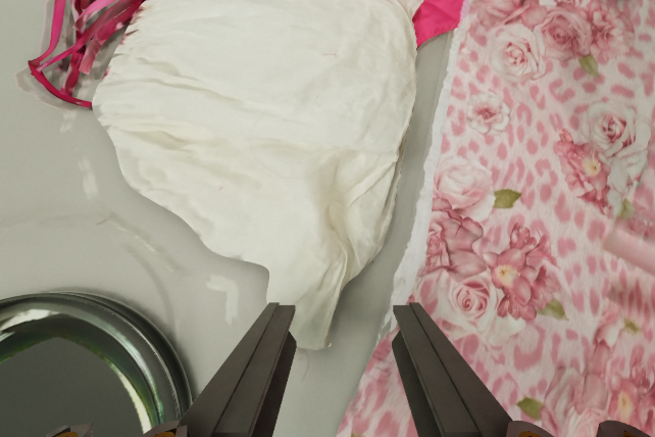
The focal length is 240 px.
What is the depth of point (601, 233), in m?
0.191
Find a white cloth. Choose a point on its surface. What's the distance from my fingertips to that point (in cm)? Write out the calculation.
Where the fingertips would meet: pixel (344, 325), depth: about 11.1 cm
White cloth: pixel (223, 133), depth: about 15.1 cm
Forward = object depth - fingertip depth = 15.1 - 11.1 = 4.0 cm
Right of the fingertips: about -7.6 cm
Down from the fingertips: about -10.3 cm
Distance = sqrt(forward^2 + right^2 + down^2) = sqrt(4.0^2 + (-7.6)^2 + (-10.3)^2) = 13.4 cm
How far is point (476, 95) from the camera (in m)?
0.205
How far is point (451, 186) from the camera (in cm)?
19.0
